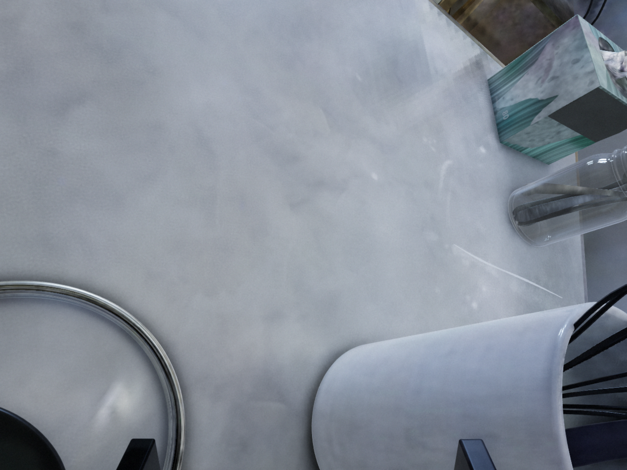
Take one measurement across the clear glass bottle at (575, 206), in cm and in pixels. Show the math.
Actual size ≈ 7.7 cm
Edge pixels: (564, 167), (584, 233)
Size in the image = √((584 − 564)² + (233 − 167)²) = 69 px
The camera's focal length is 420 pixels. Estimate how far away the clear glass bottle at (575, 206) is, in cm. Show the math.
Distance from the camera = focal length × actual size ÷ size in the image = 420 × 7.7 ÷ 69 = 46.9 cm
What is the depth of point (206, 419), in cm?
26.2
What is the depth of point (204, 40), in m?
0.358
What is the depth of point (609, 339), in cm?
15.3
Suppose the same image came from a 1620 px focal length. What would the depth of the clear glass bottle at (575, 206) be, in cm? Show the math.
Distance from the camera = focal length × actual size ÷ size in the image = 1620 × 7.7 ÷ 69 = 180.8 cm
